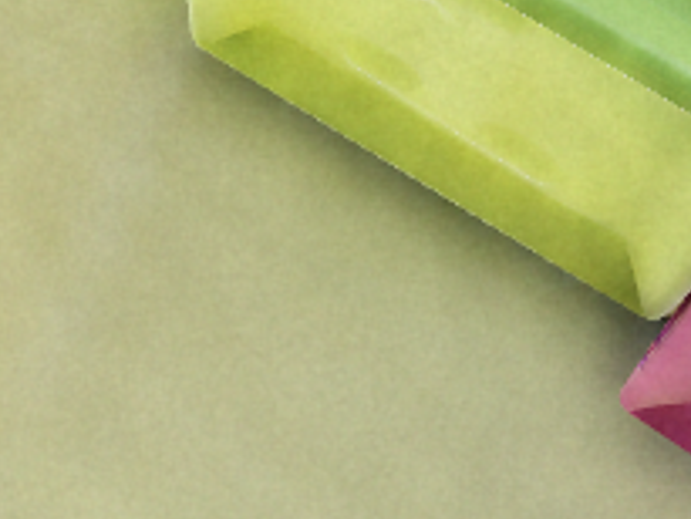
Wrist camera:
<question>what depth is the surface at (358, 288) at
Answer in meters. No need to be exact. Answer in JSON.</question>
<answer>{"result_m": 0.19}</answer>
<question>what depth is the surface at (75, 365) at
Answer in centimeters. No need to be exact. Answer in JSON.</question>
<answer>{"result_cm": 19}</answer>
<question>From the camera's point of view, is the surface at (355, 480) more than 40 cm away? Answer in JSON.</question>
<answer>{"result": false}</answer>
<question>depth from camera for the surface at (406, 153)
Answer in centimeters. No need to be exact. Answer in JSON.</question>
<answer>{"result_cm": 19}</answer>
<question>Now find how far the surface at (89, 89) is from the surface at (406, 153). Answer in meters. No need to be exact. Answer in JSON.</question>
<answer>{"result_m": 0.03}</answer>
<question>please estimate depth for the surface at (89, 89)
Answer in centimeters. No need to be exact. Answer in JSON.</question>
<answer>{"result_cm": 20}</answer>
